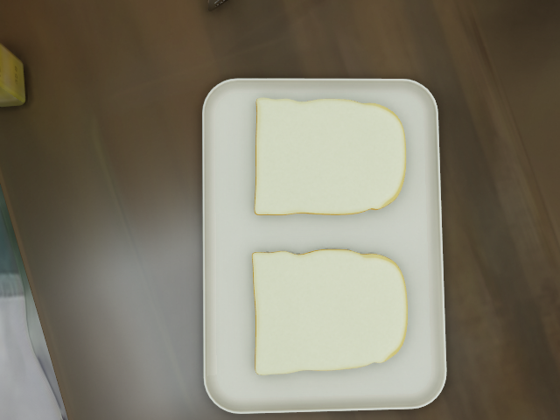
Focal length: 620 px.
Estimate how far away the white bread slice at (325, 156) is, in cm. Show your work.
Physical size ≈ 14.0 cm
Edges: (255, 156), (405, 158)
Size in the image = √((405 - 255)² + (158 - 156)²) = 150 px
Distance = focal length × physical size / size in the image = 620 × 14.0 / 150 = 57.9 cm
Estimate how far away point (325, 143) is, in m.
0.574
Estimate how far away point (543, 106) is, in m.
0.607
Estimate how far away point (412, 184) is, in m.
0.590
